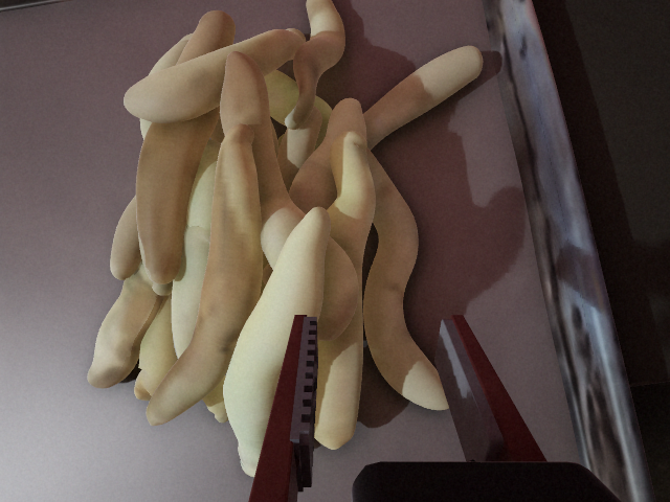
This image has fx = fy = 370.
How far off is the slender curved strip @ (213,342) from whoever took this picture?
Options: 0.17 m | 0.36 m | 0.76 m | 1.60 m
0.17 m
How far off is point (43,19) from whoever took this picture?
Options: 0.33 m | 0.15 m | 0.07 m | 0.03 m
0.33 m
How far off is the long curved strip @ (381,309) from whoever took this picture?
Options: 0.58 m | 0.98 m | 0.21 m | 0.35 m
0.21 m
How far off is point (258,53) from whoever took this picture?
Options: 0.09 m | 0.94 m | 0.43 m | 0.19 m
0.19 m
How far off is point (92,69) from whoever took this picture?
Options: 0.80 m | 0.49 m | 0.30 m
0.30 m
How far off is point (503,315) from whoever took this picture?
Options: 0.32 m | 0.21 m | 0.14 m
0.21 m
